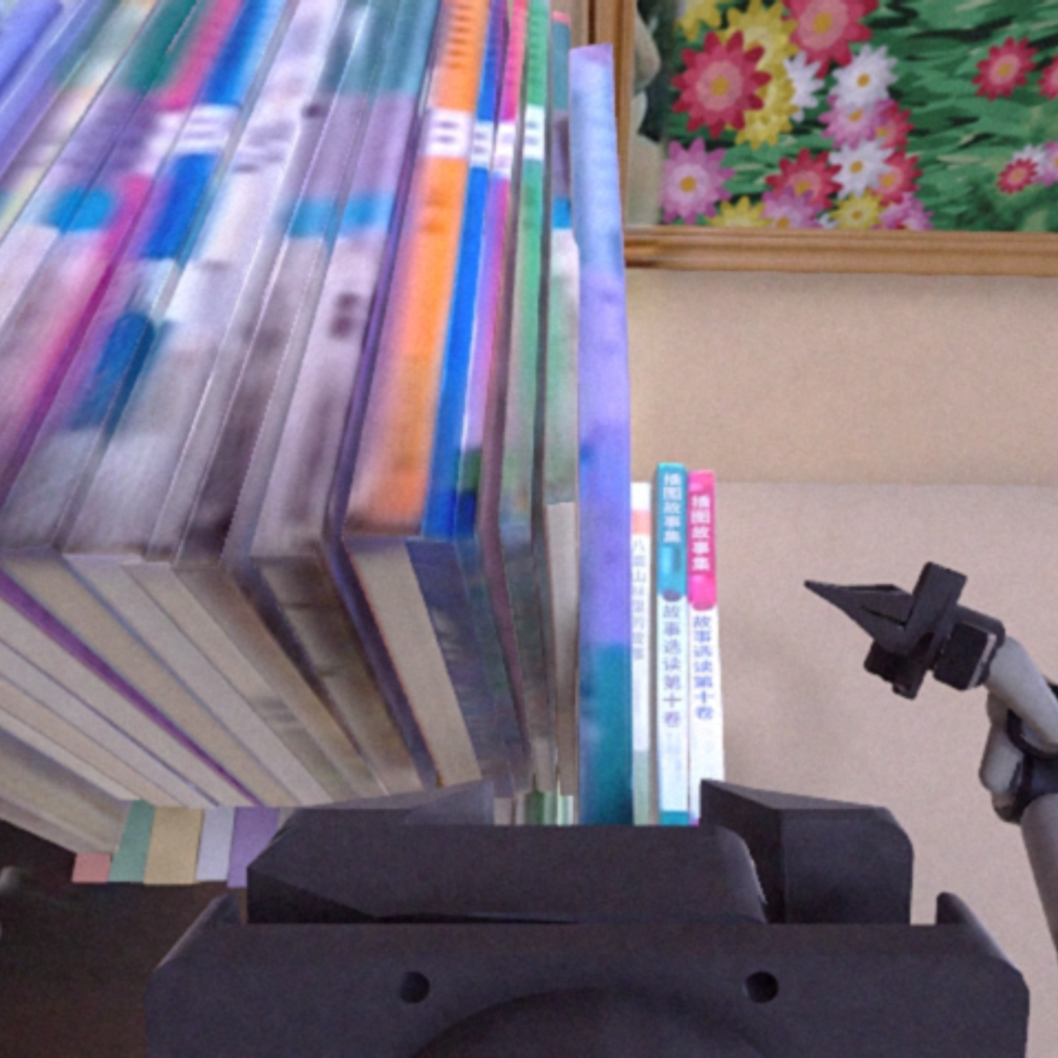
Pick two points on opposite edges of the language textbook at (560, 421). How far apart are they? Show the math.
Real span ≈ 29.9 cm
Edges: (560, 13), (560, 795)
Span in the image = 795 − 13 = 782 px
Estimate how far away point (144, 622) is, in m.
0.187
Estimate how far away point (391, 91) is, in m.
0.266
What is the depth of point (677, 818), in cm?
42.0
